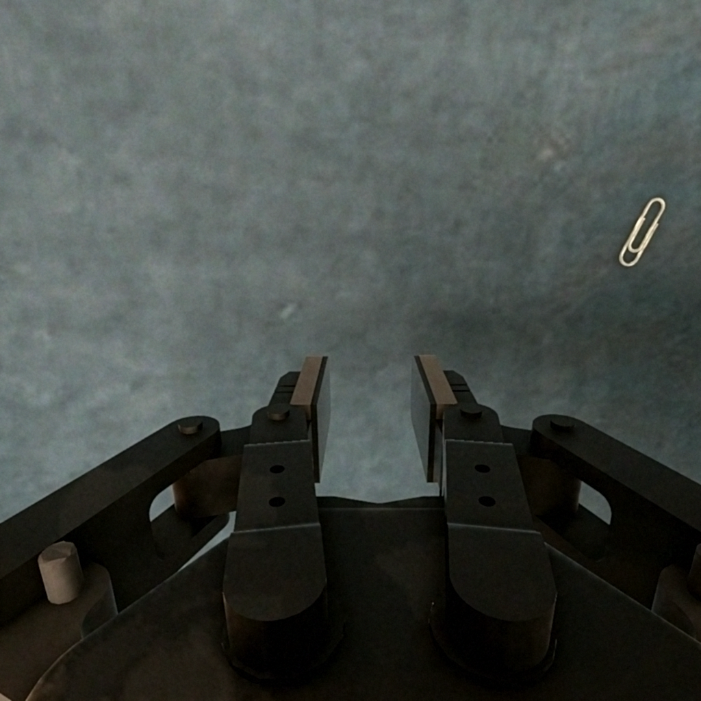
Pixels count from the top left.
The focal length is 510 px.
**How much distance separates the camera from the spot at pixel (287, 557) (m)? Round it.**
0.06 m

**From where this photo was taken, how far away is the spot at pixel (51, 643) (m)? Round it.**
0.07 m

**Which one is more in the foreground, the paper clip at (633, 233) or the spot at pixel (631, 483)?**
the spot at pixel (631, 483)

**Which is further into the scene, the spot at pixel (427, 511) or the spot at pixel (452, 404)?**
the spot at pixel (452, 404)

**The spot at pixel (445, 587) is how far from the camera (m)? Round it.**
0.07 m

